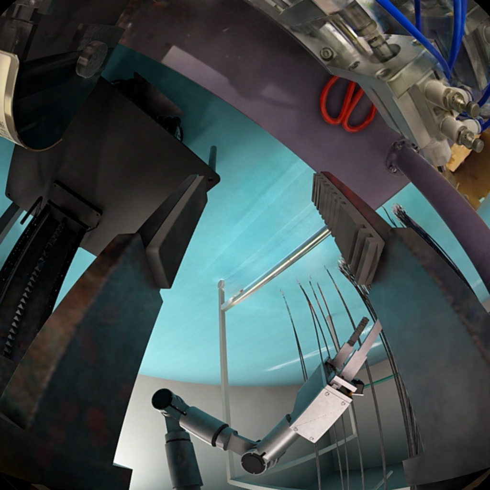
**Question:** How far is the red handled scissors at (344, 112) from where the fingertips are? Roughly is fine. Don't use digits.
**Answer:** Twenty-one centimetres.

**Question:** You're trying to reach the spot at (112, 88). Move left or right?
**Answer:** Left.

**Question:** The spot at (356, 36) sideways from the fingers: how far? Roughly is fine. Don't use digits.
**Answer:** Eight centimetres right.

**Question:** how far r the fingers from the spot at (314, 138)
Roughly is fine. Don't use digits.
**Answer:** Twenty centimetres.

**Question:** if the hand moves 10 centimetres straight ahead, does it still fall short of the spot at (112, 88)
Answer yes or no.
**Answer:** Yes.

